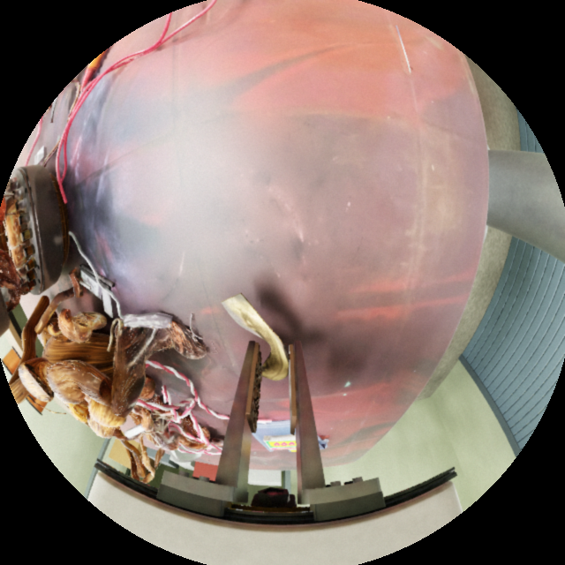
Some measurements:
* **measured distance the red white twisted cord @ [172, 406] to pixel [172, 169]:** 0.19 meters
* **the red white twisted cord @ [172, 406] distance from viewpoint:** 0.14 meters
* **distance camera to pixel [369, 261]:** 0.12 meters
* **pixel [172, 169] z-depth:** 0.09 meters
